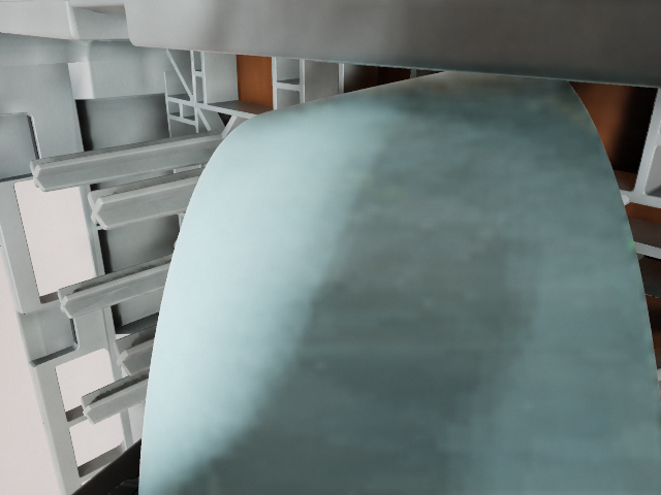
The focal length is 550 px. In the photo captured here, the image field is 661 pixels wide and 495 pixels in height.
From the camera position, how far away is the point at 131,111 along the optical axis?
0.277m

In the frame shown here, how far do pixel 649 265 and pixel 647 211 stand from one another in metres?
0.014

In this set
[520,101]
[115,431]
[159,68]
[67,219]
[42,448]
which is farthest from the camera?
[115,431]

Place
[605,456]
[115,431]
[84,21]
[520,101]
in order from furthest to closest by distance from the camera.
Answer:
1. [115,431]
2. [84,21]
3. [520,101]
4. [605,456]

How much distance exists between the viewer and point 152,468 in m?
0.055

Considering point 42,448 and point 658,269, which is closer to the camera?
point 658,269

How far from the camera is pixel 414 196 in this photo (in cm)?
5.7

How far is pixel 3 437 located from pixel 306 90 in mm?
362

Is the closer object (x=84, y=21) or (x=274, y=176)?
(x=274, y=176)

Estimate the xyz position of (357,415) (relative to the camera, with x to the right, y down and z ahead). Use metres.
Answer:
(0.002, 0.015, 0.049)

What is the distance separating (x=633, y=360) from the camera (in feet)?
0.147

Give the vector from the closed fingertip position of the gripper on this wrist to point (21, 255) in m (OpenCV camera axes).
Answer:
(-0.144, -0.030, 0.158)

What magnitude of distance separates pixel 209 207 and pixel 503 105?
3.6cm

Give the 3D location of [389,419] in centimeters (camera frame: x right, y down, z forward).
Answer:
(0.5, 1.5, 4.8)

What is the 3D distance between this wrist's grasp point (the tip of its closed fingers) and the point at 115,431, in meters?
0.429

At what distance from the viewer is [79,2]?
121 mm

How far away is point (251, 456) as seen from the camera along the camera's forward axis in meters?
0.051

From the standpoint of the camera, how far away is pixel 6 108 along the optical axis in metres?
0.232

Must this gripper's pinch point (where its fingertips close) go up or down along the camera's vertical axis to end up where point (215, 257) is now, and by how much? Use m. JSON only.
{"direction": "up", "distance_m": 0.033}

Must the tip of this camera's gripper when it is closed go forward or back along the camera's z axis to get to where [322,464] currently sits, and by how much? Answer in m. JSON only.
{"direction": "back", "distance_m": 0.045}

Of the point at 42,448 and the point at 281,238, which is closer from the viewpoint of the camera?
the point at 281,238

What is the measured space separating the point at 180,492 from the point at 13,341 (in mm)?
398

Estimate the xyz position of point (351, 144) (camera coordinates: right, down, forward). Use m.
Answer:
(0.002, -0.012, 0.065)

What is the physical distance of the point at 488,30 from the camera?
0.176 ft

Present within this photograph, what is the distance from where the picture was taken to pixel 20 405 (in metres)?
0.403

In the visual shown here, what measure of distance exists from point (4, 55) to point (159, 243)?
0.119 meters

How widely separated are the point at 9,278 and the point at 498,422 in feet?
0.866
